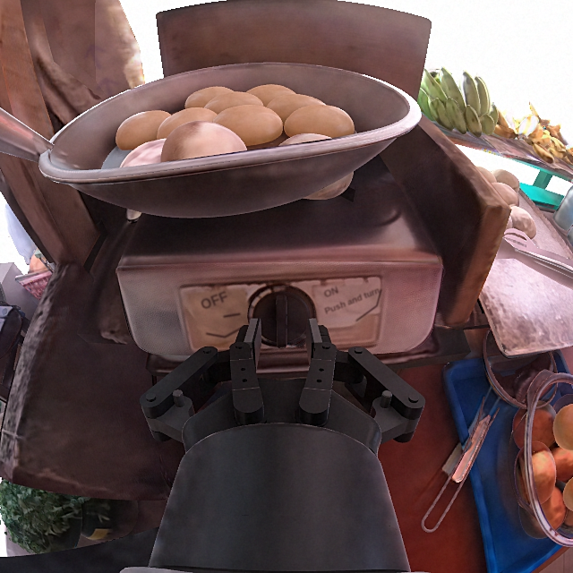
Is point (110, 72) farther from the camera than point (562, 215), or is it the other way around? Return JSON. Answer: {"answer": "point (562, 215)"}
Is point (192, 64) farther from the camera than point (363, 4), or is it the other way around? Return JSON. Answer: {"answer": "point (192, 64)"}
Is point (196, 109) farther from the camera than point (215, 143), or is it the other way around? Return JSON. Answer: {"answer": "point (196, 109)"}
